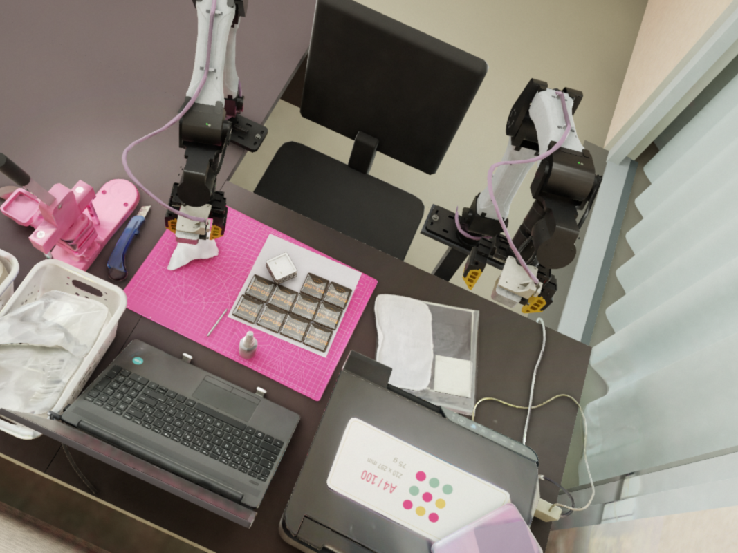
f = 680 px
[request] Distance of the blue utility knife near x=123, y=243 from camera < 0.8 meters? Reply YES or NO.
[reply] NO
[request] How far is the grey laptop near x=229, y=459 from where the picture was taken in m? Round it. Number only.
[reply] 1.2
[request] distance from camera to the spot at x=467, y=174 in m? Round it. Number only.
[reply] 2.6
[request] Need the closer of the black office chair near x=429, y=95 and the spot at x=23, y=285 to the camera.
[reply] spot at x=23, y=285
